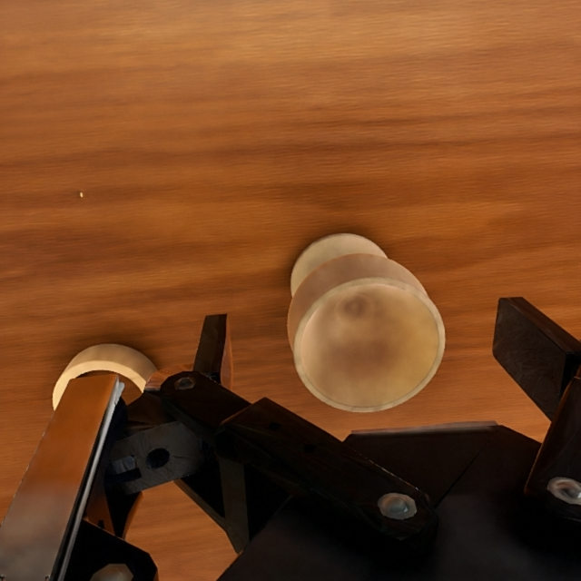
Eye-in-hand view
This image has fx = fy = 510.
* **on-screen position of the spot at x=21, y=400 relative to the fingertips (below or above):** below
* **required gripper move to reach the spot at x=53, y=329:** 118 millimetres to the left, 19 millimetres down and 36 millimetres forward
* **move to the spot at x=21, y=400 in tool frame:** 137 millimetres to the left, 53 millimetres down and 36 millimetres forward
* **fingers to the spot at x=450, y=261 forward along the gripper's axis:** 35 millimetres
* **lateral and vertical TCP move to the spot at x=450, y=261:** 45 millimetres to the right and 7 millimetres up
